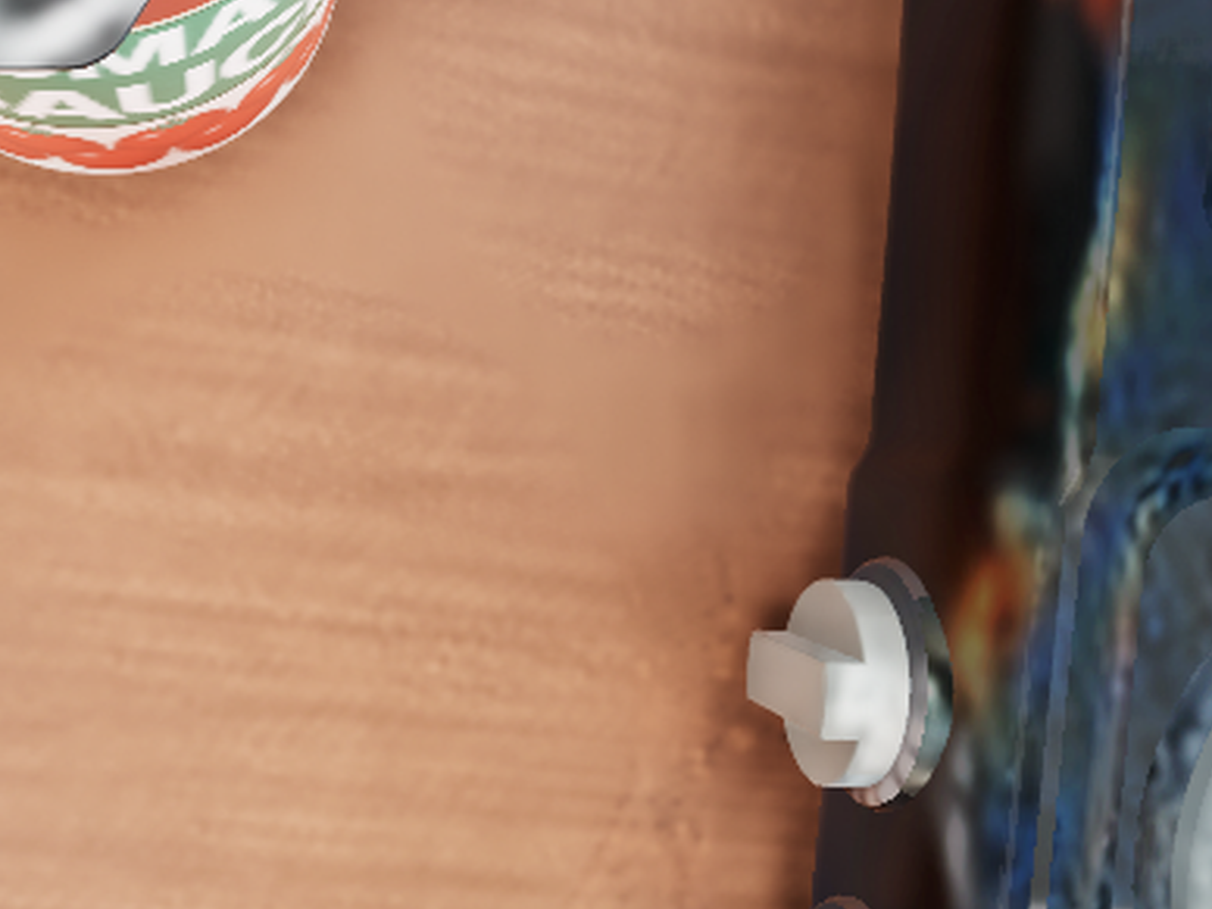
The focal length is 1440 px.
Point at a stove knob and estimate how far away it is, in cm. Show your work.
Location: (829, 670)
Endpoints: (827, 581), (827, 786)
Size in the image = 786 − 581 = 205 px
Actual size ≈ 2.8 cm
Depth = focal length × actual size / size in the image = 1440 × 2.8 / 205 = 19.7 cm
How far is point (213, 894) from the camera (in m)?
0.203
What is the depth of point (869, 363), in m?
0.213
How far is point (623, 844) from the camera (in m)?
0.212
